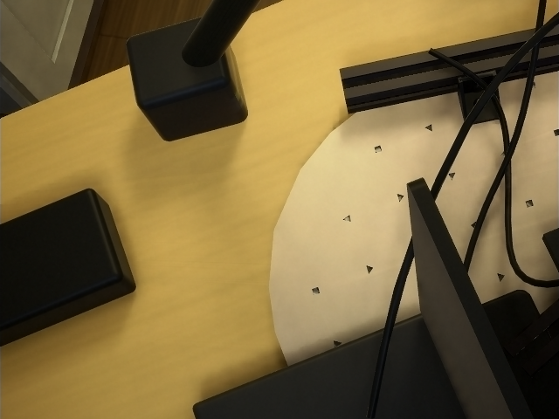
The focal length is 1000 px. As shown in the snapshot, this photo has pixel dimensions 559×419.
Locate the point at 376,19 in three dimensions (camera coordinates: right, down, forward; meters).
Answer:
(0.074, -0.145, 0.769)

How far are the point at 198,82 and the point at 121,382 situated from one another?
219 mm

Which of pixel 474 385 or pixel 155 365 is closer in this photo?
pixel 474 385

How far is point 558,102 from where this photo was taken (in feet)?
2.343

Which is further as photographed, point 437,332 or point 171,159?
point 171,159

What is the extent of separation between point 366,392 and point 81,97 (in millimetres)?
325

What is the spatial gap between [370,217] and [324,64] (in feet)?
0.434

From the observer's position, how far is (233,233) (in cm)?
73.4

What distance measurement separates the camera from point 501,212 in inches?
27.41

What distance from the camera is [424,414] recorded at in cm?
64.3

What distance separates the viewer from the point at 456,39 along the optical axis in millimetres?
754

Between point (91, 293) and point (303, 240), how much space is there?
15.3 cm

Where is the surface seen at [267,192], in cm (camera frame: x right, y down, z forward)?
(-0.9, -1.3, 73.9)

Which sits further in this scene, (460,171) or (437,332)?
(460,171)

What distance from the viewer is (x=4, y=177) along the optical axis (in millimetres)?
775

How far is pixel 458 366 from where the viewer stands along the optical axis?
533 millimetres

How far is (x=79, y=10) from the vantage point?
149.2cm
